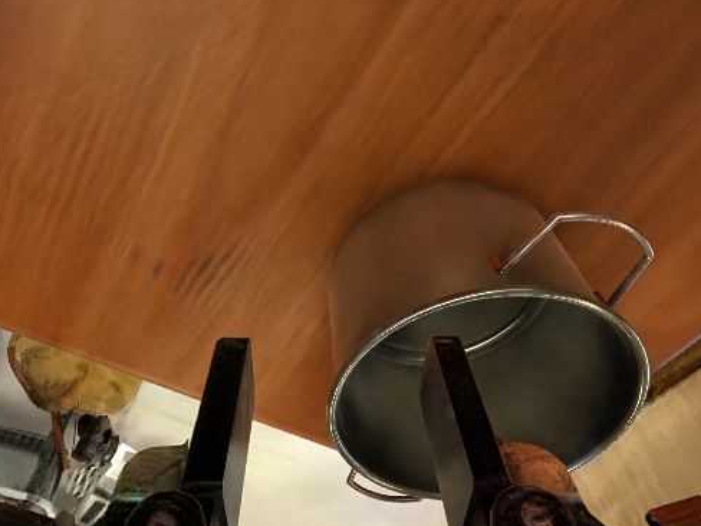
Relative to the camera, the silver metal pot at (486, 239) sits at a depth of 0.165 m.
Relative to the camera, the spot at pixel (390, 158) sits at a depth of 0.192 m.
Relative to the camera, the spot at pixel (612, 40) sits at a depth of 0.173 m.
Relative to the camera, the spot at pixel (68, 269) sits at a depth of 0.211 m.
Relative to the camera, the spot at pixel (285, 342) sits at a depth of 0.241 m.
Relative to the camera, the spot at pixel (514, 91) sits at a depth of 0.181 m.
